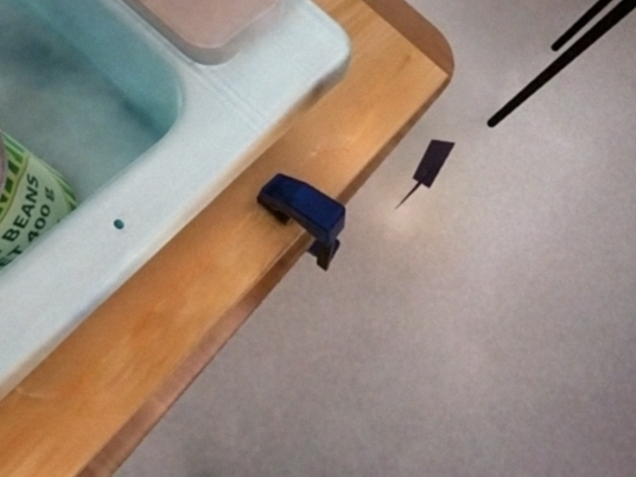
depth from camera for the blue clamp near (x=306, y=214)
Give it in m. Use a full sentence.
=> The camera is separated from the blue clamp near (x=306, y=214) by 0.189 meters.
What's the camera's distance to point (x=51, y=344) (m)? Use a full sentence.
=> From the lens, point (x=51, y=344) is about 0.131 meters away.
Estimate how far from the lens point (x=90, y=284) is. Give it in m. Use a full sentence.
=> Point (x=90, y=284) has a depth from the camera of 0.131 meters.
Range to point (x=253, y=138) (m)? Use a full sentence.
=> From the lens, point (x=253, y=138) is about 0.150 meters away.
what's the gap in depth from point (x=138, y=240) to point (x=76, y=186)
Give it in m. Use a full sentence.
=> How much farther point (x=76, y=186) is than point (x=138, y=240) from the camera: 0.054 meters.
